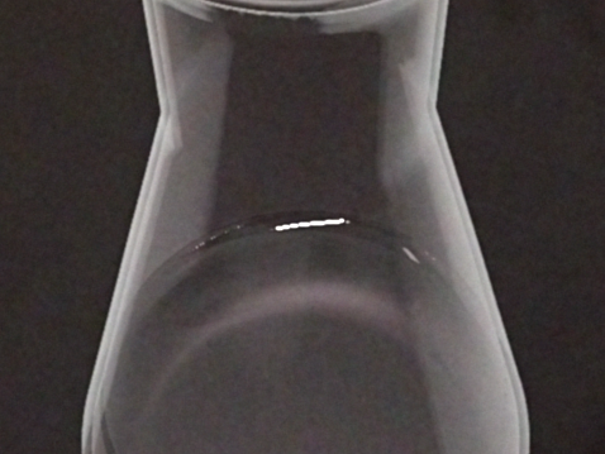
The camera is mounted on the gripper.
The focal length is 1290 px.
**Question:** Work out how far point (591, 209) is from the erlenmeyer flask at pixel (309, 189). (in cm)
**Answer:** 15.1 cm

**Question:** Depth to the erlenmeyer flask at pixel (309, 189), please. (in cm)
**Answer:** 15.3 cm

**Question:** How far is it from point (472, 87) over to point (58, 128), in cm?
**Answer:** 9.9 cm

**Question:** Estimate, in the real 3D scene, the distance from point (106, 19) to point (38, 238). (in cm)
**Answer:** 6.7 cm

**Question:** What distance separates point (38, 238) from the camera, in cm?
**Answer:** 28.7 cm

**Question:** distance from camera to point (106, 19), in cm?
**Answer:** 32.5 cm

